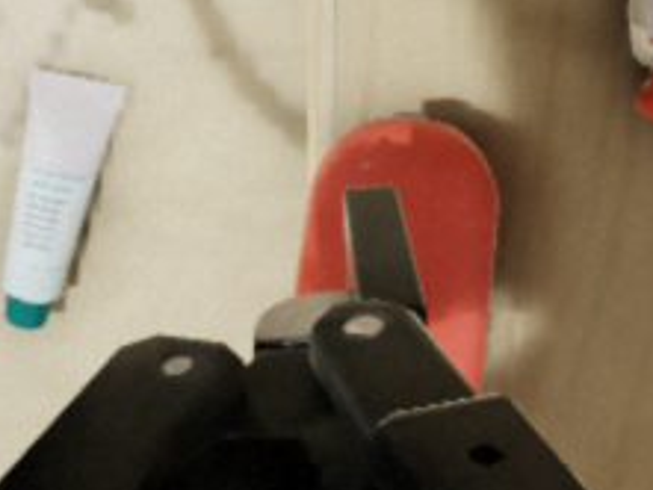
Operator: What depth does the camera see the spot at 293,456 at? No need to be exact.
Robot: 12cm
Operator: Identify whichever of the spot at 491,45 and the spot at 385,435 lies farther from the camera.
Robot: the spot at 491,45
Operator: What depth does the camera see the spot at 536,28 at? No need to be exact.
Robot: 23cm
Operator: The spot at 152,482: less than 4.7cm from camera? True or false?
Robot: false
